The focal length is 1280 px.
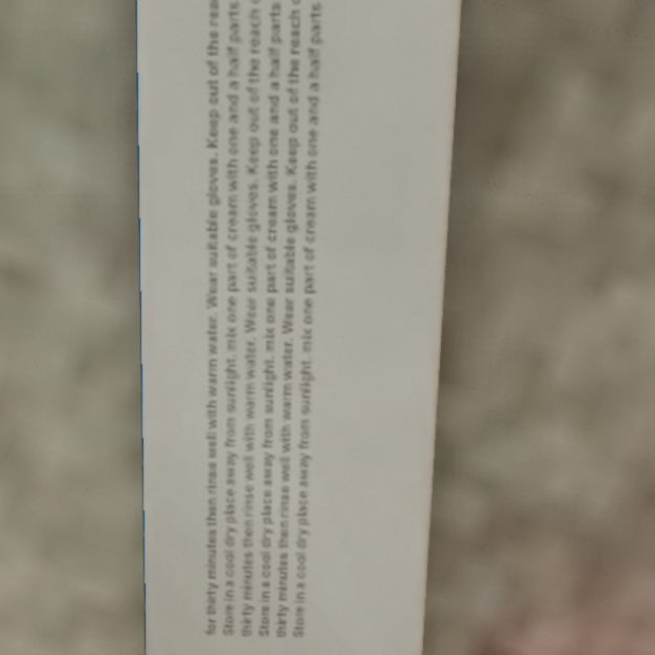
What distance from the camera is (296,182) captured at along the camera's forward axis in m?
0.120

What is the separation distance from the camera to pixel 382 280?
12.3 cm

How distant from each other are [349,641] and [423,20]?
62 millimetres

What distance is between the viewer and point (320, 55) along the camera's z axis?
0.385 ft

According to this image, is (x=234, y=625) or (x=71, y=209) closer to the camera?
(x=234, y=625)

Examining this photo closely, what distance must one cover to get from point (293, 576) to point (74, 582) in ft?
0.194

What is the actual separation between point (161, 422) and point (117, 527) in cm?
5.5

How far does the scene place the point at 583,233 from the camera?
16.7 cm

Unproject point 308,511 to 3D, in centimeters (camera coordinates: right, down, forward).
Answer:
(-0.2, 1.9, 12.8)

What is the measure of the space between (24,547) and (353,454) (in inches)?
2.75

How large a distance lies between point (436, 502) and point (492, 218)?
4.0cm

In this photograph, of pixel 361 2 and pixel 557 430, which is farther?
pixel 557 430

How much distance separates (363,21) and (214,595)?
0.192 feet

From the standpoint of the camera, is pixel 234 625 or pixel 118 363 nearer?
pixel 234 625

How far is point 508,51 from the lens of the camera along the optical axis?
16.2 cm

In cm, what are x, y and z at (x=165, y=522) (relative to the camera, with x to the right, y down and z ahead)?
(-1.7, 2.0, 12.9)

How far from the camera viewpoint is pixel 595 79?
0.163 meters

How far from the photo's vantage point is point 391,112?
0.390 ft

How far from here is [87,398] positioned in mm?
172

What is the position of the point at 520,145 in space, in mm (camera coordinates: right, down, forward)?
(24, -23, 164)

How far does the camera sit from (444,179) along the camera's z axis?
121 millimetres
